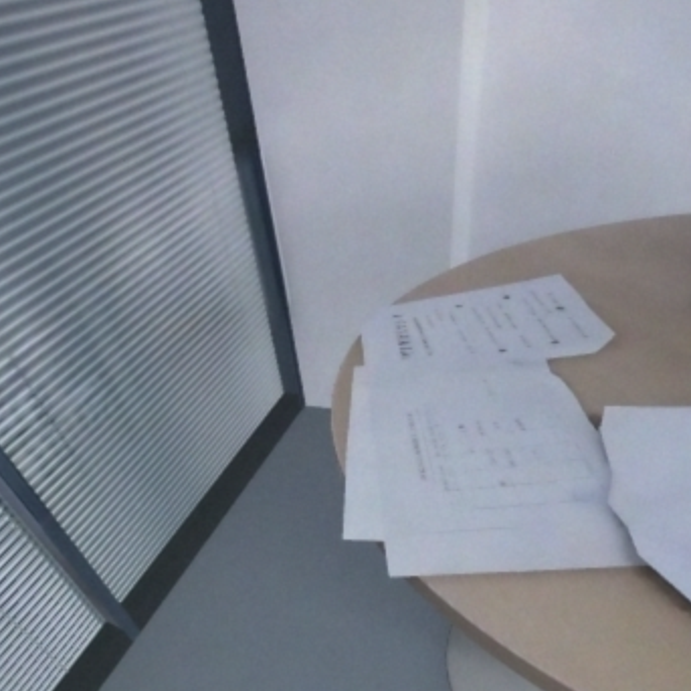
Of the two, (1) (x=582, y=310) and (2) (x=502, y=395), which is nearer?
(2) (x=502, y=395)

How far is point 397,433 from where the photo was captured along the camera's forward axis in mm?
553

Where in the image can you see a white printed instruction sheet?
[556,328]

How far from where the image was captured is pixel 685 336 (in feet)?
2.099

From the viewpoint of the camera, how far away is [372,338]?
741mm

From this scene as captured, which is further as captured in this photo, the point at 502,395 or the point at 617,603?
the point at 502,395

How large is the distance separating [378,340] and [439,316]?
99 mm

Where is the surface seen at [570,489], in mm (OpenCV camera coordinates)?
(224, 141, 453)

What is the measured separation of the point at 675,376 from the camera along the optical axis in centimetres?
57.9

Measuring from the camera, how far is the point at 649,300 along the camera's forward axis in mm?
719

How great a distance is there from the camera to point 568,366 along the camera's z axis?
2.038 feet

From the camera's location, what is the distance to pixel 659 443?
0.472m

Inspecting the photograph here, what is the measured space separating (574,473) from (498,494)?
0.228 feet

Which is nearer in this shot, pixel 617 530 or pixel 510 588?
pixel 510 588

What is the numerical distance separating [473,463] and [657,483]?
142 millimetres

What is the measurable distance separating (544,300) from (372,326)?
227 mm

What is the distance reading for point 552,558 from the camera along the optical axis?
39.3cm

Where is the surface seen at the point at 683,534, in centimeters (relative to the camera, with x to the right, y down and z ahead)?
(28.2, 15.7, 39.8)
